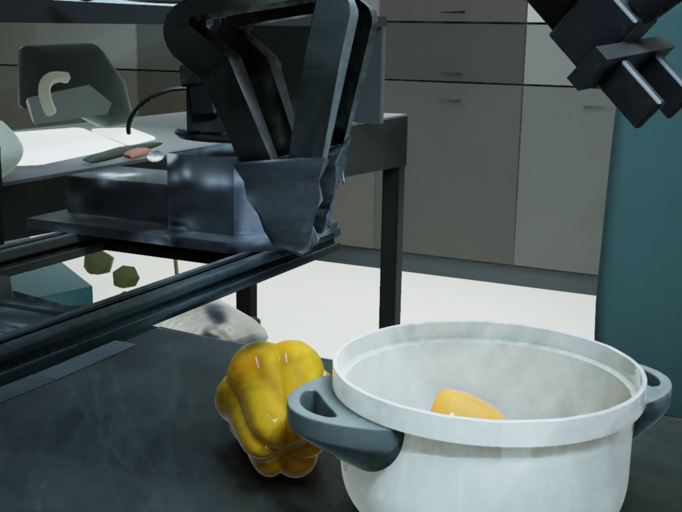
Measured in 3D, the distance from the surface at (550, 480) to the surface at (263, 421) is 0.120 m.
Measured from the camera, the surface at (182, 304) is 0.651 m away.
The depth of the surface at (270, 166) is 0.295 m.
The distance between the lens and the surface at (614, 496) is 0.351 m.
The depth of the surface at (550, 480) is 0.332 m.
From where the picture was taken, the surface at (196, 228) is about 0.776 m away.
From the viewpoint of this photo, the surface at (263, 421) is 0.397 m away.
